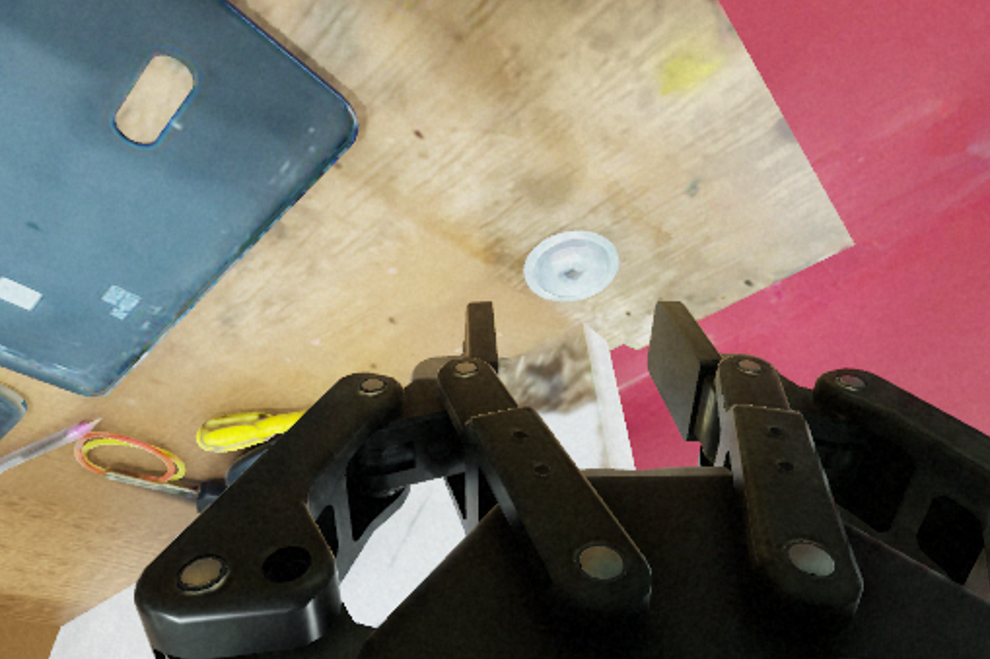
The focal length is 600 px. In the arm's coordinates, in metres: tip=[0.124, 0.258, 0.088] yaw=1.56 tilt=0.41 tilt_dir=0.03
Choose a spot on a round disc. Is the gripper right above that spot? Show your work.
Round disc: at (559, 263)
Spot straight below the gripper: (558, 256)
Error right in the image ≈ 0.001 m
Error up in the image ≈ -0.003 m
Image right, in the arm's axes = (cos(yaw), sin(yaw)) = (cos(1.56), sin(1.56)) = (0.011, 1.000)
Image up, in the arm's axes = (-sin(yaw), cos(yaw)) = (-1.000, 0.011)
Move = error right * image right + error up * image up = 0.001 * (0.011, 1.000) + (-0.003) * (-1.000, 0.011) = (0.003, 0.001) m
Goal = tip + move = (0.124, 0.258) + (0.003, 0.001) = (0.127, 0.259) m
Length of the move = sqrt(0.003^2 + 0.001^2) = 0.003 m
Lined up (within 0.02 m)? 0.003 < 0.02, so yes
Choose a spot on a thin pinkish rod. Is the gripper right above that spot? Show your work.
Thin pinkish rod: at (34, 451)
Spot straight below the gripper: (558, 256)
Error right in the image ≈ -0.216 m
Error up in the image ≈ -0.104 m
Image right, in the arm's axes = (cos(yaw), sin(yaw)) = (cos(1.56), sin(1.56)) = (0.011, 1.000)
Image up, in the arm's axes = (-sin(yaw), cos(yaw)) = (-1.000, 0.011)
Move = error right * image right + error up * image up = -0.216 * (0.011, 1.000) + (-0.104) * (-1.000, 0.011) = (0.102, -0.217) m
Goal = tip + move = (0.124, 0.258) + (0.102, -0.217) = (0.226, 0.041) m
Length of the move = sqrt(0.102^2 + (-0.217)^2) = 0.240 m
Lined up (within 0.02 m)? 0.240 >= 0.02, so no
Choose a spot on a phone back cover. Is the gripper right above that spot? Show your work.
Phone back cover: at (92, 263)
Spot straight below the gripper: (558, 256)
Error right in the image ≈ -0.143 m
Error up in the image ≈ -0.001 m
Image right, in the arm's axes = (cos(yaw), sin(yaw)) = (cos(1.56), sin(1.56)) = (0.011, 1.000)
Image up, in the arm's axes = (-sin(yaw), cos(yaw)) = (-1.000, 0.011)
Move = error right * image right + error up * image up = -0.143 * (0.011, 1.000) + (-0.001) * (-1.000, 0.011) = (-0.001, -0.143) m
Goal = tip + move = (0.124, 0.258) + (-0.001, -0.143) = (0.123, 0.115) m
Length of the move = sqrt((-0.001)^2 + (-0.143)^2) = 0.143 m
Lined up (within 0.02 m)? 0.143 >= 0.02, so no
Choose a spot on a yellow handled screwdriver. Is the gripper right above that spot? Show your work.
Yellow handled screwdriver: at (238, 432)
Spot straight below the gripper: (558, 256)
Error right in the image ≈ -0.122 m
Error up in the image ≈ -0.084 m
Image right, in the arm's axes = (cos(yaw), sin(yaw)) = (cos(1.56), sin(1.56)) = (0.011, 1.000)
Image up, in the arm's axes = (-sin(yaw), cos(yaw)) = (-1.000, 0.011)
Move = error right * image right + error up * image up = -0.122 * (0.011, 1.000) + (-0.084) * (-1.000, 0.011) = (0.083, -0.123) m
Goal = tip + move = (0.124, 0.258) + (0.083, -0.123) = (0.207, 0.135) m
Length of the move = sqrt(0.083^2 + (-0.123)^2) = 0.148 m
Lined up (within 0.02 m)? 0.148 >= 0.02, so no
